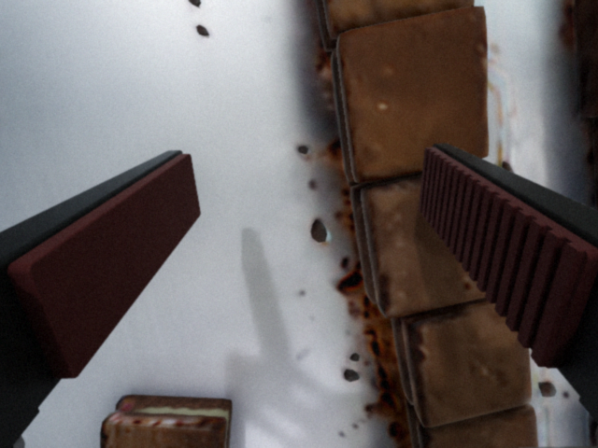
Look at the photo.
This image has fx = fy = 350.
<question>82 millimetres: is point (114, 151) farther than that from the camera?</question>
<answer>Yep</answer>
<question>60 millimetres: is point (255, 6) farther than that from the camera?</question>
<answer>Yep</answer>
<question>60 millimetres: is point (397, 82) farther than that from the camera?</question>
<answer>Yep</answer>
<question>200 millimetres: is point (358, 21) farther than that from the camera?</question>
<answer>Nope</answer>
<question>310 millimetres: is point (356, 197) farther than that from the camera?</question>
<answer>Nope</answer>
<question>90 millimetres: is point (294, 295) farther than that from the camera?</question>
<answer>Yep</answer>
